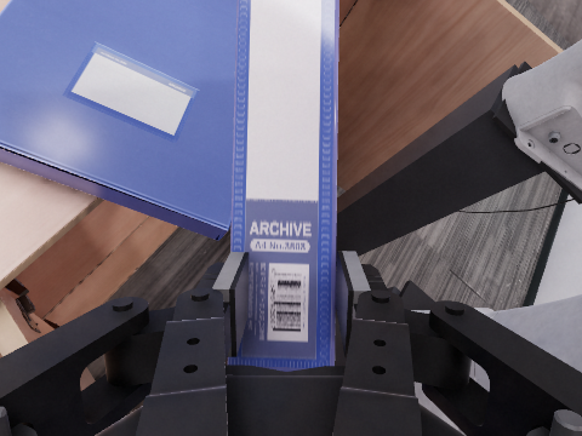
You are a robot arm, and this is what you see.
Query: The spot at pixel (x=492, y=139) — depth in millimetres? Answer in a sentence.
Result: Relative to the camera, the spot at pixel (x=492, y=139) sits at a depth of 679 millimeters.
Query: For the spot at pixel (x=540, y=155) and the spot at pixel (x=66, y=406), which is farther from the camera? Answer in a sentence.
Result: When the spot at pixel (x=540, y=155) and the spot at pixel (x=66, y=406) are compared by camera distance, the farther is the spot at pixel (x=540, y=155).
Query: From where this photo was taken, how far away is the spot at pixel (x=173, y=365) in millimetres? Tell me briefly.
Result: The depth of the spot at pixel (x=173, y=365) is 76 millimeters.
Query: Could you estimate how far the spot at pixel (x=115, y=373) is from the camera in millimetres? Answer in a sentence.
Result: The distance between the lens and the spot at pixel (x=115, y=373) is 106 millimeters.
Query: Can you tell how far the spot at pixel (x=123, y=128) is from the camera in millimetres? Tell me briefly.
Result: The depth of the spot at pixel (x=123, y=128) is 368 millimeters.
